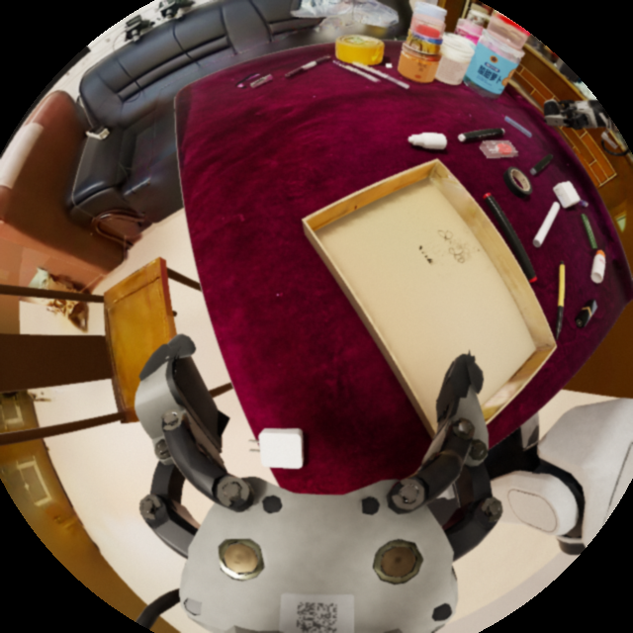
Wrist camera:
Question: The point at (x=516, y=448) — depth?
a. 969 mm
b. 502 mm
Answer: b. 502 mm

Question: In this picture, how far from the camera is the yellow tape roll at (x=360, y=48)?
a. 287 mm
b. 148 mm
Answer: a. 287 mm

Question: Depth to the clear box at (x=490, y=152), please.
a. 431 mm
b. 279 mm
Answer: b. 279 mm

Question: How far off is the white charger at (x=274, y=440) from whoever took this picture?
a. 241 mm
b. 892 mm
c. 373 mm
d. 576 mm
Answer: a. 241 mm

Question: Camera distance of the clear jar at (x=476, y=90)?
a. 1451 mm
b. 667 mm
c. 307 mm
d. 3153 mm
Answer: c. 307 mm

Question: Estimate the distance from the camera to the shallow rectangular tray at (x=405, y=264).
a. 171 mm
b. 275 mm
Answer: b. 275 mm

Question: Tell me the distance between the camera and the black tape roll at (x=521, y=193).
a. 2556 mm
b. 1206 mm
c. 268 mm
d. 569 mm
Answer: c. 268 mm

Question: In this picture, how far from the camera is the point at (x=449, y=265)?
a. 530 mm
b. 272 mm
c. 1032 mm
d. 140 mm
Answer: b. 272 mm

